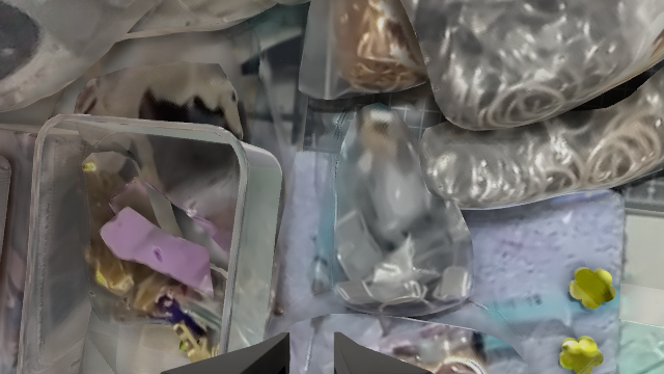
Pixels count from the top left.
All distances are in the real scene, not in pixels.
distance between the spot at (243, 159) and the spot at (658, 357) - 229 millimetres.
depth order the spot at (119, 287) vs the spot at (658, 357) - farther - The spot at (119, 287).
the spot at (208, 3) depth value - 238 millimetres.
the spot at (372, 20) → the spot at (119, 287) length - 216 millimetres.
